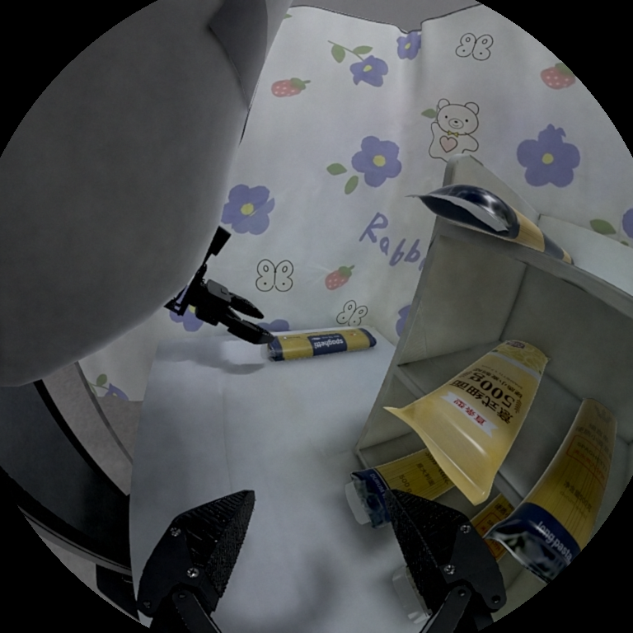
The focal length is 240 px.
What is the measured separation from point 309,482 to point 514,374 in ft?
0.930

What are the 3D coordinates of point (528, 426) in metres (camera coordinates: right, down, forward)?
(0.214, 0.111, 0.162)

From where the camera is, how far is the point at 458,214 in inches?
5.47

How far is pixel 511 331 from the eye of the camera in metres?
0.316

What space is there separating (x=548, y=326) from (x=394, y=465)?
0.308 meters

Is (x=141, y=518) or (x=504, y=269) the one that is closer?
(x=141, y=518)

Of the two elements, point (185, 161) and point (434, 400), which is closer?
point (185, 161)

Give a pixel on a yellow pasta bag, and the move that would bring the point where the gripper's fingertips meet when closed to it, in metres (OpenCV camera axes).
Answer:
(473, 401), offset (0.123, -0.038, 0.032)

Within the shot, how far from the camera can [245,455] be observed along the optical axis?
0.980ft

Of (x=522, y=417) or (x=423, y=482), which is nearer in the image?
(x=522, y=417)

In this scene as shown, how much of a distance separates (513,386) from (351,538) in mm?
248

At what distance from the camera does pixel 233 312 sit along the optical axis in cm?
41.3

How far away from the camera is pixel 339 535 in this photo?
206 mm

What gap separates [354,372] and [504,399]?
36.7cm

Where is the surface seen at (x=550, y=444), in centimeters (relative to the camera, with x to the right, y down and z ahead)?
(23.0, 12.6, 13.5)

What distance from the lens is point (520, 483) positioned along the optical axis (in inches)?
4.26

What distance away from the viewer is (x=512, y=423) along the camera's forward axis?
0.136m

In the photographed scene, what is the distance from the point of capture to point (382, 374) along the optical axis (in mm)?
518
